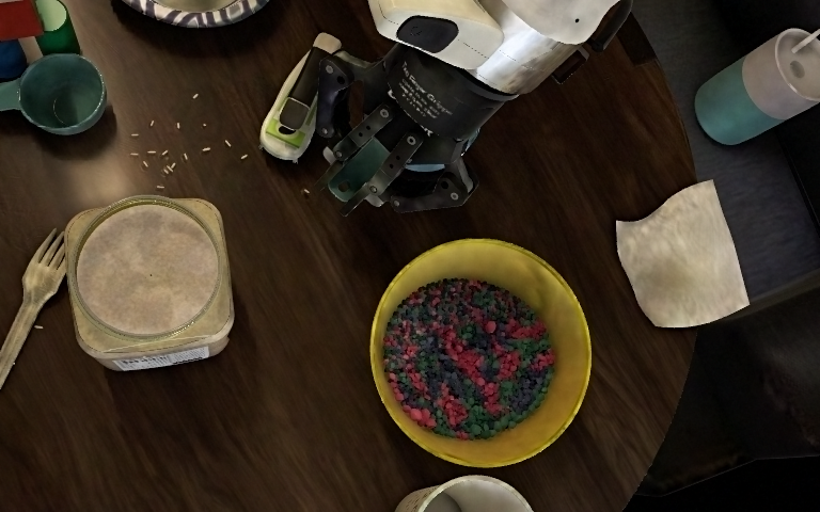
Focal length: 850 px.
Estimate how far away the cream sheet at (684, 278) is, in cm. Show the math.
Actual size ≈ 11.1 cm
Edges: (661, 206), (700, 324)
Size in the image = √((700 - 661)² + (324 - 206)²) = 124 px
Depth = focal length × actual size / size in the image = 850 × 11.1 / 124 = 76.1 cm
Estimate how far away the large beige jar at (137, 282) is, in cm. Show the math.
Actual size ≈ 9.7 cm
Edges: (69, 292), (229, 269)
Size in the image = √((229 - 69)² + (292 - 269)²) = 162 px
Depth = focal length × actual size / size in the image = 850 × 9.7 / 162 = 50.9 cm
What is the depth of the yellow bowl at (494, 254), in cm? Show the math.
Actual size ≈ 17.3 cm
Edges: (481, 238), (481, 466)
Size in the image = 466 - 238 = 228 px
Depth = focal length × actual size / size in the image = 850 × 17.3 / 228 = 64.5 cm
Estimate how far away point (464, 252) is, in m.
0.67
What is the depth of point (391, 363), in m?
0.66
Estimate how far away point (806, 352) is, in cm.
116.7
